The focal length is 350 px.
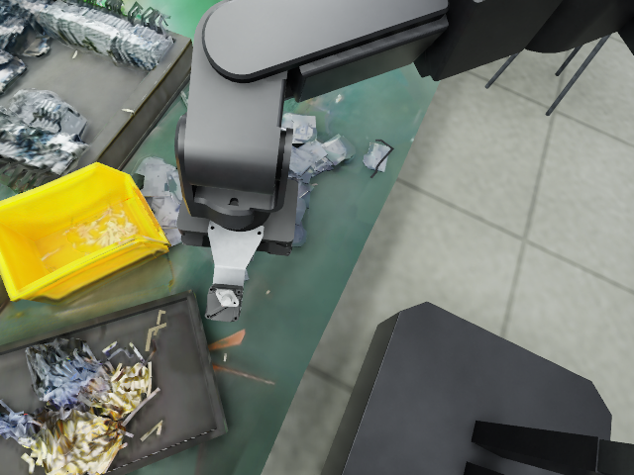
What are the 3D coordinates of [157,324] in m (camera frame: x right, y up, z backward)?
(-0.172, -0.093, -0.376)

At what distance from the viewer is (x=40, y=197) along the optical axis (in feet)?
1.188

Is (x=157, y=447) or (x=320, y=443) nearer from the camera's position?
(x=157, y=447)

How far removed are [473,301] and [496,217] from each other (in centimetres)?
39.0

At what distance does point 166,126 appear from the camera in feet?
1.635

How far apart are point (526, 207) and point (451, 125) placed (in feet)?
1.590

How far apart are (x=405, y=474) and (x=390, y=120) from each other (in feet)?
2.517

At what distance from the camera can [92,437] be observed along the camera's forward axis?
331 millimetres

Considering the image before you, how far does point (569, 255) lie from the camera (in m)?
1.392

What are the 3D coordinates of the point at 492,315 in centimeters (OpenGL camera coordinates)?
(62.6, -27.7, -124.7)

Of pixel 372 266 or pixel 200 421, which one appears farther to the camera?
pixel 372 266

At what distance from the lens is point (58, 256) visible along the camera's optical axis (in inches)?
15.80

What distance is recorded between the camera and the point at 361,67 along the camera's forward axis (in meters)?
0.240

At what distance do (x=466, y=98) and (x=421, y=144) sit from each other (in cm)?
40.1

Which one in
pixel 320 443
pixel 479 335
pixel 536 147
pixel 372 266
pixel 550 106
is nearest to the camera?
pixel 479 335

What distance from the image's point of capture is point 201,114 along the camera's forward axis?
213 millimetres

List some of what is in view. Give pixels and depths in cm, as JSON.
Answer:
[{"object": "grey plate", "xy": [152, 183], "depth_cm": 45.2}, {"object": "yellow bin", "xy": [79, 200], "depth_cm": 39.5}, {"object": "small black tray", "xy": [183, 375], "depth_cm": 36.6}]

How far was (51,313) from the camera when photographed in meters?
0.384
